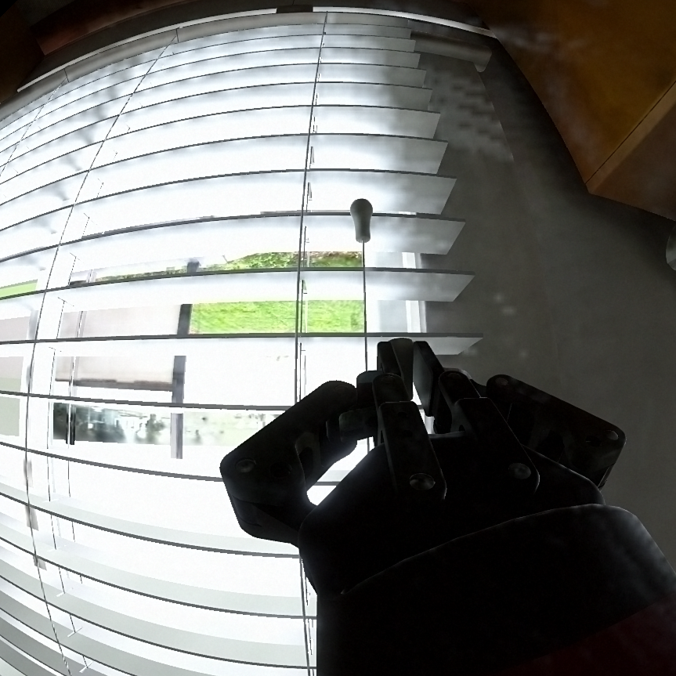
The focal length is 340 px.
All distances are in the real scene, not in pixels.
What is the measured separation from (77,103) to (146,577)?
0.573 metres

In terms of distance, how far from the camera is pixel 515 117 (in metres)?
0.433

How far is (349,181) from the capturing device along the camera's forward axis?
0.822 ft

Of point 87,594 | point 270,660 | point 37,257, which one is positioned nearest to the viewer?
point 270,660

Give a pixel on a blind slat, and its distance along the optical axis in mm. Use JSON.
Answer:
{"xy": [225, 634], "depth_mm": 174}

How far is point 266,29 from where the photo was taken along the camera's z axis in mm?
324

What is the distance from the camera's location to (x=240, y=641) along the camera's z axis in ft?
0.545

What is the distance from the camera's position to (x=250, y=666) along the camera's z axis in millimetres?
176

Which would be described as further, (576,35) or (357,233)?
(576,35)

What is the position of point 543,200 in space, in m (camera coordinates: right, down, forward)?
(0.276, -0.192, 0.379)

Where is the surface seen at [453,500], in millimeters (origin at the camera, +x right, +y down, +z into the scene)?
(28, 39, 72)

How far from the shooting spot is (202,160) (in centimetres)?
27.0

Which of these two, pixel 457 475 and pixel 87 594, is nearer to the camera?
pixel 457 475

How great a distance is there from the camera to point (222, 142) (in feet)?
0.824

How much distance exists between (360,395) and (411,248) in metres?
0.180

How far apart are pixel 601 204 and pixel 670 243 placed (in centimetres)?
13.4

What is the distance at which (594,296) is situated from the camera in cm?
34.4

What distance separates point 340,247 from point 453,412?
19.3 centimetres
